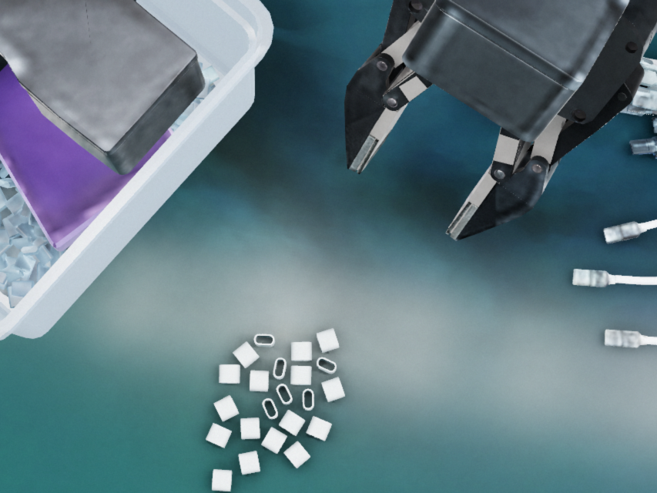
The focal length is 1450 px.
<question>is the spot at pixel (621, 77) nearer to camera compared to the spot at pixel (32, 343)
True or false?</question>
<answer>True.</answer>
<question>how far apart the spot at pixel (608, 297) and the spot at pixel (32, 343)
Report lengths in centimetres.</question>
<answer>I'd say 30.3 centimetres.</answer>
<question>Compute the depth of the spot at pixel (338, 219) in camera coordinates. Report lengths in centimetres.</question>
<answer>The camera is 76.9 centimetres from the spot at pixel (338, 219).</answer>
<question>The spot at pixel (149, 292) from the spot at pixel (28, 360), distance in centimetres?</question>
<answer>Straight line: 7.2 centimetres.</answer>
<question>Camera distance of the spot at pixel (143, 364) in centimetres?</question>
<answer>About 75.6 centimetres.</answer>
